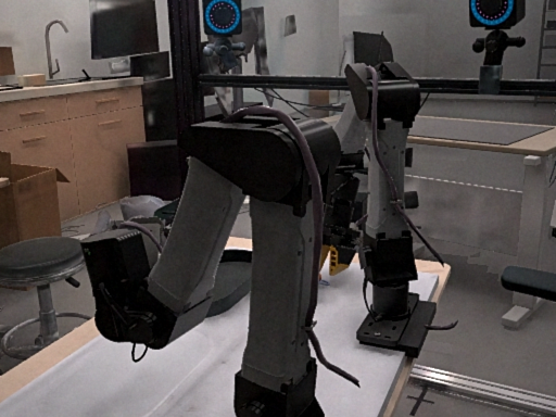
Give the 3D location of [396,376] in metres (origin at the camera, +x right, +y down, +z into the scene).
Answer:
(0.181, 0.256, 0.926)

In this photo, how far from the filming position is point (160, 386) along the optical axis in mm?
897

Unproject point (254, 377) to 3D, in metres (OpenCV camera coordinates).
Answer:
(-0.023, 0.169, 0.609)

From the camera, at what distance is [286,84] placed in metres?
1.995

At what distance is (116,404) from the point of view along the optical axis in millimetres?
854

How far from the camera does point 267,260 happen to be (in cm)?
57.4

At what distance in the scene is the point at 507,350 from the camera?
2.227m

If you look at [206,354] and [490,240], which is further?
[490,240]

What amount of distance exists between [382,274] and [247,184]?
570 mm

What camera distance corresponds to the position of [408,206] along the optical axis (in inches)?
106.49

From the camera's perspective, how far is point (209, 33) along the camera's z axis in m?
1.999

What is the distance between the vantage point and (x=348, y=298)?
1181mm

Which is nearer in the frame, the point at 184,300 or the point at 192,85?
the point at 184,300

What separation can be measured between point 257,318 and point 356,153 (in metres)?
0.665

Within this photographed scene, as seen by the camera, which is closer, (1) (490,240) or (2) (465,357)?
(2) (465,357)

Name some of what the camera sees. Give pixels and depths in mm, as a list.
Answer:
- stool (28, 258): 1937 mm
- office chair (525, 281): 1117 mm

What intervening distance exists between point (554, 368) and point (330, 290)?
1.285m

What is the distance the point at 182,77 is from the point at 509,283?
1.406 meters
